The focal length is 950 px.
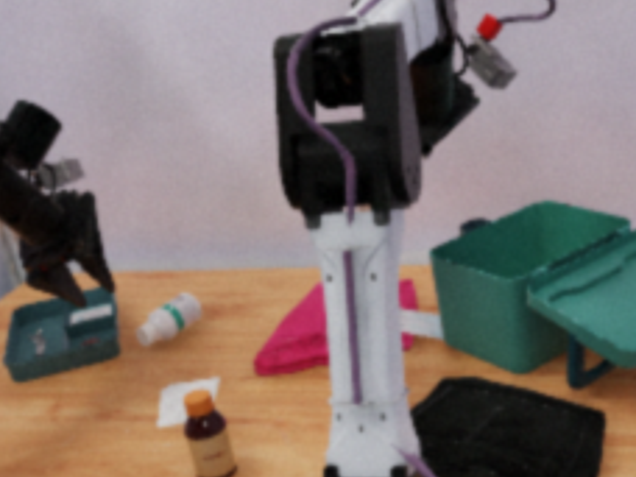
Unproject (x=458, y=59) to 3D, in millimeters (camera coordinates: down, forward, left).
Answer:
(-249, 1332, -198)

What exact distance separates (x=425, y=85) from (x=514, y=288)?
0.252 metres

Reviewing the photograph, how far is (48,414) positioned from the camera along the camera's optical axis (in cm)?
119.9

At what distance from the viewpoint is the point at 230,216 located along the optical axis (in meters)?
1.557

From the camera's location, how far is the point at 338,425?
683mm

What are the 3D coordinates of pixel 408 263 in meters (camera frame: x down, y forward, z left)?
(0.040, 1.479, -0.143)

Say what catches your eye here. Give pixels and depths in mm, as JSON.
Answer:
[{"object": "brown bottle", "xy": [196, 430], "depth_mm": 962}, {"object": "folded black cloth", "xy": [536, 430], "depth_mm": 937}, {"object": "dark green tray", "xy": [48, 313], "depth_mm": 1486}]

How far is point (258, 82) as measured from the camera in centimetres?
145.0

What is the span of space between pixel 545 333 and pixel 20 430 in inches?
25.39

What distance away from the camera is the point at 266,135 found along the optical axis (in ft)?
4.851

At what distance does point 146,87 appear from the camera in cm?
151.8

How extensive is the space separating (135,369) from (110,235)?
43.4 centimetres

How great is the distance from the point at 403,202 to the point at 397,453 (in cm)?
18.0

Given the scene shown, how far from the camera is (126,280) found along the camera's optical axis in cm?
159.1

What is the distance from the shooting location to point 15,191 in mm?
1075
